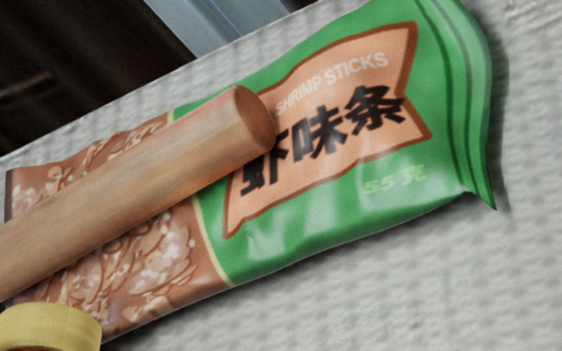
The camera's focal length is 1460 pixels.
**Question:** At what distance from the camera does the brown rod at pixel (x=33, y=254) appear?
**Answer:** Approx. 52.4 centimeters.

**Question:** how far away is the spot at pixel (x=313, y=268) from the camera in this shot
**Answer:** Approx. 49.0 centimeters.

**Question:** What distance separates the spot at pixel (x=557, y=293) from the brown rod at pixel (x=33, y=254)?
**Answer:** Approx. 19.4 centimeters.

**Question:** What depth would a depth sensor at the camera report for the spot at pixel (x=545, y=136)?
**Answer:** Approx. 46.7 centimeters.

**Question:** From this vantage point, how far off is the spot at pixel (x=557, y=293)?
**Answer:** Approx. 43.2 centimeters.

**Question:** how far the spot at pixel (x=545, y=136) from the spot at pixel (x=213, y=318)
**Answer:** Approx. 12.9 centimeters.

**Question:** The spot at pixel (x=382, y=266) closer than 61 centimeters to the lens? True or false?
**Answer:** True.

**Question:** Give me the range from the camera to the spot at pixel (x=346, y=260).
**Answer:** Approx. 48.4 centimeters.

